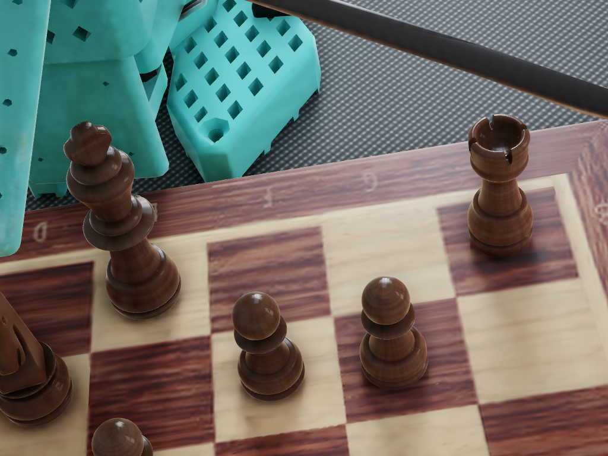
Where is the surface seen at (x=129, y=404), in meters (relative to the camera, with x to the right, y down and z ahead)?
(-0.042, 0.042, 0.276)

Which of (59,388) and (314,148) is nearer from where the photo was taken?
(59,388)

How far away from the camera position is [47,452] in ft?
0.888

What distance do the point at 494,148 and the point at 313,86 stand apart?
11.1cm

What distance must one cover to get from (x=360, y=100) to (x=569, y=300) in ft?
0.383

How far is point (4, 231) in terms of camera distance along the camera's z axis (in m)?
0.220

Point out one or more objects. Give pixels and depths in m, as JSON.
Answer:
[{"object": "dark brown king", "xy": [137, 270], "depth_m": 0.282}, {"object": "dark brown rook", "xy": [491, 205], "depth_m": 0.279}, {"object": "dark brown pawn", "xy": [393, 344], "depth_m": 0.261}]

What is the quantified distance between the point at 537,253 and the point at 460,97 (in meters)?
0.089

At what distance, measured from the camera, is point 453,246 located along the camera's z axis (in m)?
0.293

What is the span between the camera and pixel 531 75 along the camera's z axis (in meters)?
0.124

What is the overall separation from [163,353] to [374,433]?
58 mm

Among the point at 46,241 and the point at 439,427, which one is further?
the point at 46,241

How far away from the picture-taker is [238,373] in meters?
0.271

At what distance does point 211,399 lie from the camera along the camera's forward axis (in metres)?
0.274

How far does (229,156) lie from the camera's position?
1.117ft

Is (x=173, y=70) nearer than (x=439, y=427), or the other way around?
(x=439, y=427)

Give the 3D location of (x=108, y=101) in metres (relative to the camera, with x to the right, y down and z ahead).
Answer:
(-0.050, -0.032, 0.295)

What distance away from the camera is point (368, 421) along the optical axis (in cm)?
26.4
